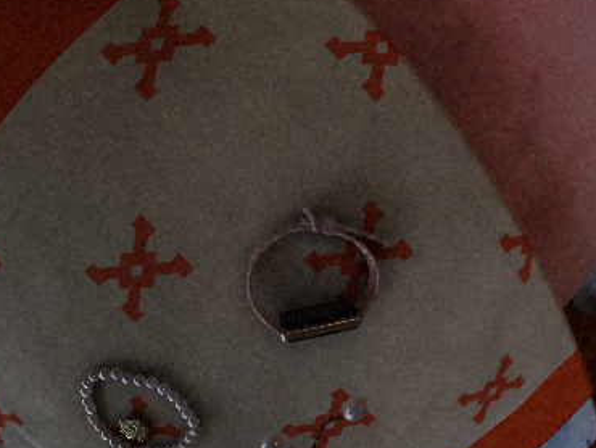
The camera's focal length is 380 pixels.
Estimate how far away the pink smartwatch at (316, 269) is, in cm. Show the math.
Physical span ≈ 6.4 cm
Edges: (287, 342), (336, 221)
Span in the image = √((336 − 287)² + (342 − 221)²) = 131 px
Depth = focal length × physical span ÷ span in the image = 380 × 6.4 ÷ 131 = 18.6 cm
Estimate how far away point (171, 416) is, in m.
0.215
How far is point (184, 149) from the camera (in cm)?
18.4
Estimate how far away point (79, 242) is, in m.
0.191
